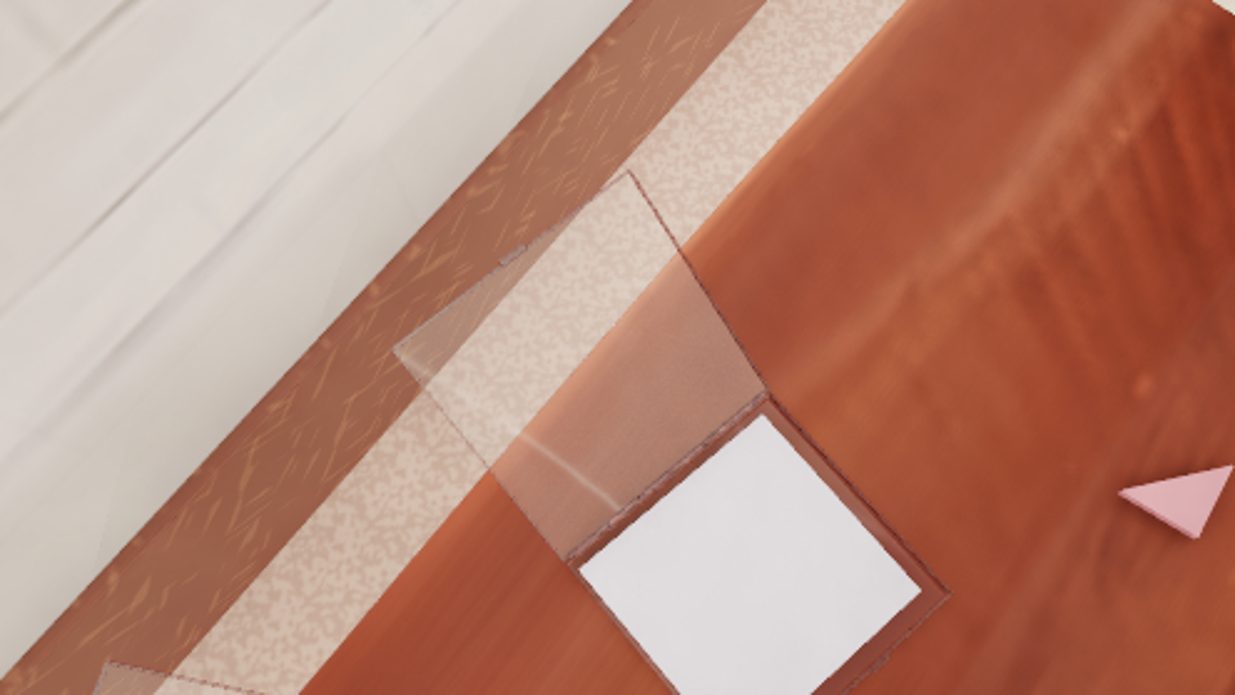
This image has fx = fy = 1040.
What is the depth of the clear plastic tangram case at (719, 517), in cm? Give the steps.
Actual size ≈ 22.4 cm
Endpoints: (506, 254), (855, 685)
Size in the image = √((855 − 506)² + (685 − 254)²) = 555 px
Depth = focal length × actual size ÷ size in the image = 1040 × 22.4 ÷ 555 = 42.0 cm
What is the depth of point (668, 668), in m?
0.426
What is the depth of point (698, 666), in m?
0.427
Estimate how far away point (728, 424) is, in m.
0.448
